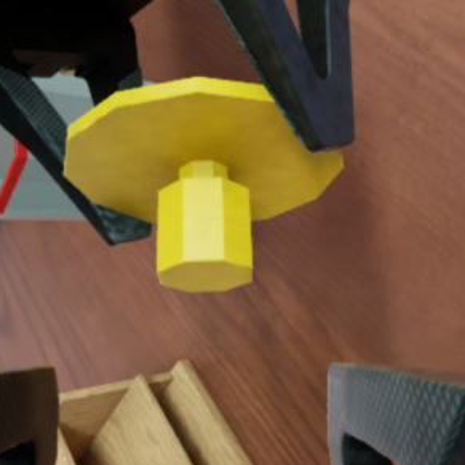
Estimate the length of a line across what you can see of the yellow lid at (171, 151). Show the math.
True span ≈ 4.5 cm
Endpoints: (107, 97), (254, 220)
Span in the image = √((254 − 107)² + (220 − 97)²) = 192 px
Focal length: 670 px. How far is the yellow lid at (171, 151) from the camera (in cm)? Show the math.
Distance from the camera = focal length × true span / span in the image = 670 × 4.5 / 192 = 15.7 cm
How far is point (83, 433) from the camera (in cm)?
46.4
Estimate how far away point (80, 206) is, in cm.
18.7
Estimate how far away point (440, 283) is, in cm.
35.7
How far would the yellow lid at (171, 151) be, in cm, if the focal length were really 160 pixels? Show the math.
Distance from the camera = focal length × true span / span in the image = 160 × 4.5 / 192 = 3.8 cm
